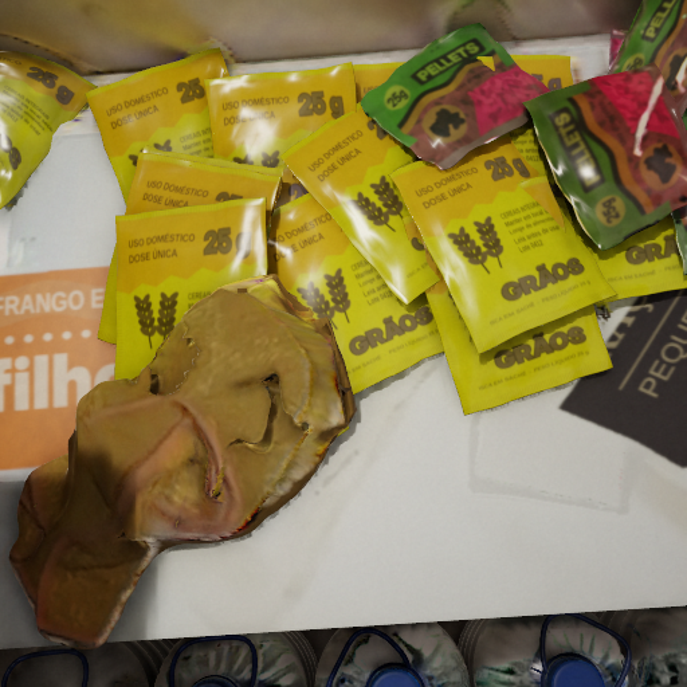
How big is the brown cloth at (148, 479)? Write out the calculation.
Real size ≈ 19.6 cm
Edge pixels: (20, 586), (332, 327)
Size in pixels = √((332 − 20)² + (586 − 327)²) = 405 px
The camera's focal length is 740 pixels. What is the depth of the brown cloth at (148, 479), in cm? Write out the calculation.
Distance = focal length × real size / size in pixels = 740 × 19.6 / 405 = 35.8 cm
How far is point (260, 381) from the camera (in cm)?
34.2
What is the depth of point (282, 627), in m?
0.357
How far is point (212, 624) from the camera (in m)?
0.359
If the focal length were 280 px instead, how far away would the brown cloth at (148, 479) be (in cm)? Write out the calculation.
Distance = focal length × real size / size in pixels = 280 × 19.6 / 405 = 13.6 cm
